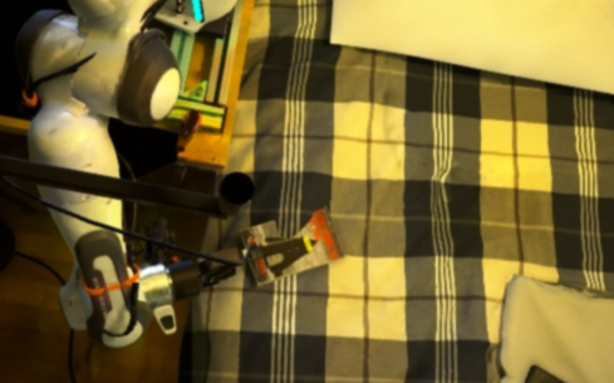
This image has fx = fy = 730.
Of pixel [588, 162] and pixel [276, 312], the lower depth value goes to pixel [276, 312].
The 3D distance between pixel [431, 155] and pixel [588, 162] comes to 34 cm.
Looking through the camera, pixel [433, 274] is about 141 cm away.
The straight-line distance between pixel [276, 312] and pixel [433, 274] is 31 cm.
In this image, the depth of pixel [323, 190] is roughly 139 cm.
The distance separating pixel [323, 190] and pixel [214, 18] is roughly 38 cm.
